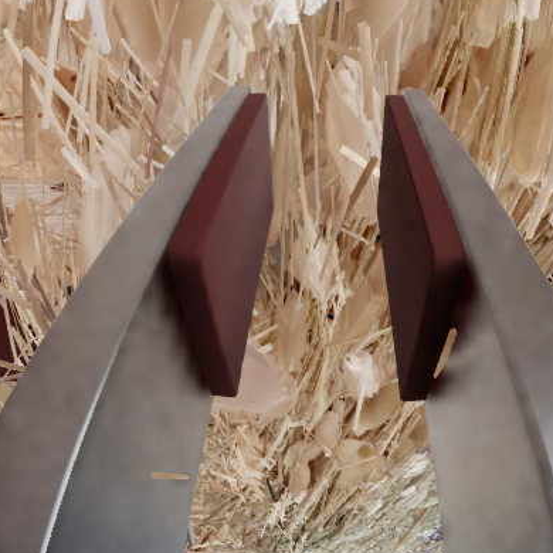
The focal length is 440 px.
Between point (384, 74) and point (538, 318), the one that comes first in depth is point (538, 318).
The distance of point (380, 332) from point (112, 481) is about 11.9 centimeters.
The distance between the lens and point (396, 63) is 8.5 centimeters.
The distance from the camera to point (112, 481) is 2.6 centimeters.
